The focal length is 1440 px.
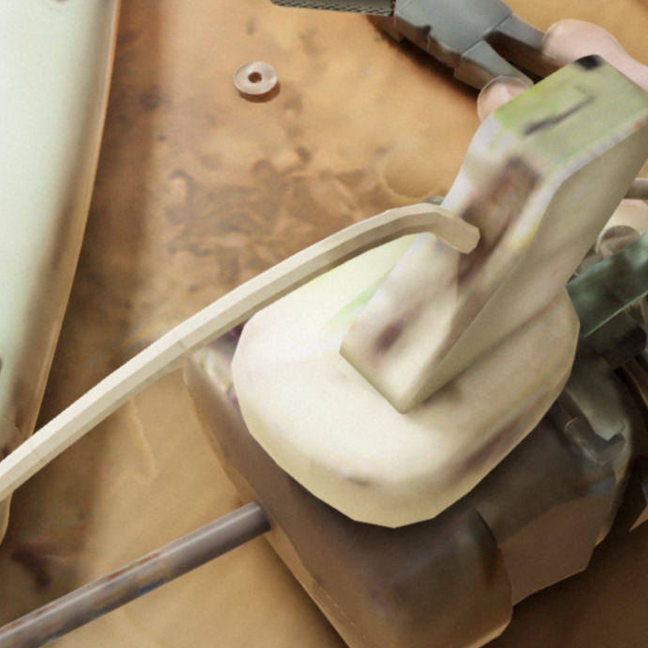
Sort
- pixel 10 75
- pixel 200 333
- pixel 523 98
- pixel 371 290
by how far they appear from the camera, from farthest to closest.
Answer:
pixel 10 75 > pixel 371 290 > pixel 523 98 > pixel 200 333

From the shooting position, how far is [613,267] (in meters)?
0.334

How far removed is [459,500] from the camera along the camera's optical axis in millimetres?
308

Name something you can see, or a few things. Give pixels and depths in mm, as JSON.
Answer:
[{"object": "cream white cable", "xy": [400, 227], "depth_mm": 253}, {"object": "small washer", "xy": [249, 69], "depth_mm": 455}]

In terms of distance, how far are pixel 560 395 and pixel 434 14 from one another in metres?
0.172

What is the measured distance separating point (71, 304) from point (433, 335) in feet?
0.562

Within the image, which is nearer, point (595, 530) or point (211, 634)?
point (595, 530)

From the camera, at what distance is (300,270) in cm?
24.3

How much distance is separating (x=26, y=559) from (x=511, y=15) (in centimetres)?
22.1

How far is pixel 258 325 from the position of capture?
0.952ft

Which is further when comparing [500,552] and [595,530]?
[595,530]

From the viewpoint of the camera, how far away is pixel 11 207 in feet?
1.238

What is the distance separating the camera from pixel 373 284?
0.291 m

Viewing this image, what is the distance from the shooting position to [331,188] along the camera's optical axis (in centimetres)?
43.4

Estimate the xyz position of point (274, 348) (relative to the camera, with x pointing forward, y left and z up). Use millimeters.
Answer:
(285, 10, -5)

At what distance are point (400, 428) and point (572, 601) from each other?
4.54 inches

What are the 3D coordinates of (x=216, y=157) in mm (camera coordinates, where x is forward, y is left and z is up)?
(440, 33, 51)

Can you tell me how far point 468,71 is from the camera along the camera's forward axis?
1.461 ft
